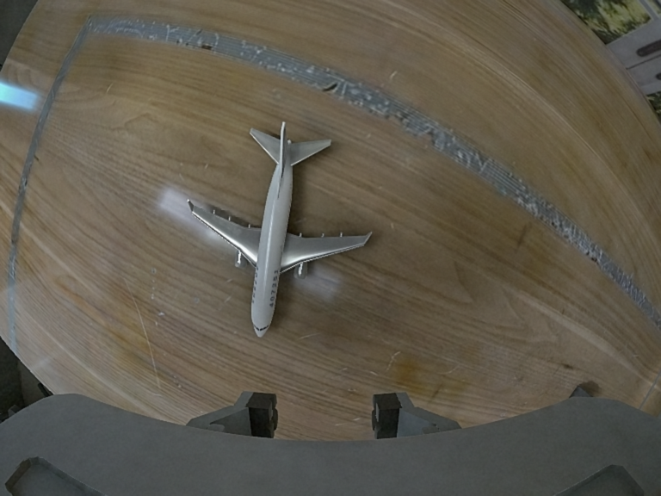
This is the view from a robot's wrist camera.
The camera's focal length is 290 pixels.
In the real scene, the toy airplane seen at 268,260 and the spot at 511,92 are separated by 10 inches, point to point.
The distance between the lens and the toy airplane seen at 268,260 is 7 inches.
The distance from the camera to the spot at 417,404 is 9 inches.
The Euclidean distance from the spot at 241,110 to the spot at 360,176 measures 4 inches.
The distance from the camera to the spot at 81,191 is 8 inches.
The spot at 473,273 sits 8 inches from the camera.
